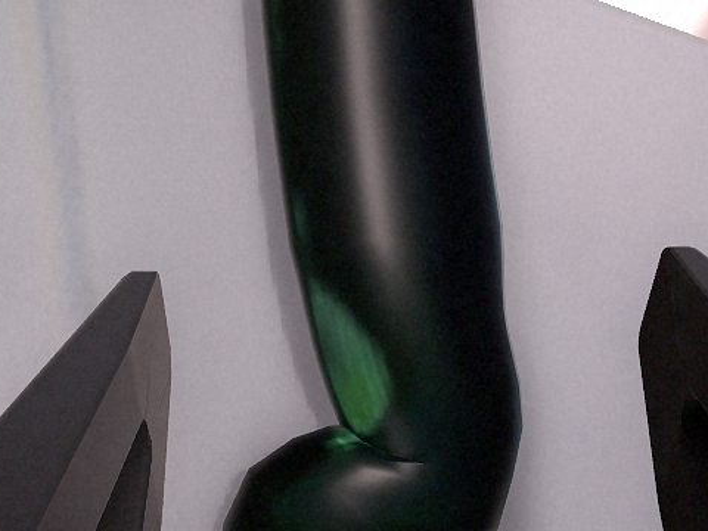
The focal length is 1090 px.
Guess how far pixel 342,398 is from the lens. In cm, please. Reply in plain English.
It's roughly 13.7 centimeters from the lens.

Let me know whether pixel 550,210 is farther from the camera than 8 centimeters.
yep

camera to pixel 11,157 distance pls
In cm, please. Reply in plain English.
About 14.8 centimeters from the camera.

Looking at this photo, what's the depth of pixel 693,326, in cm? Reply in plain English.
Approximately 9.8 centimeters.

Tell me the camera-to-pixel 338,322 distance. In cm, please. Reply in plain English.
Close to 13.4 centimeters.

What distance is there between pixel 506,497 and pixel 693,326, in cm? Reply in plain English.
approx 5.3 centimeters

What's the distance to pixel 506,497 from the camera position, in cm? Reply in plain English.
14.3 centimeters.

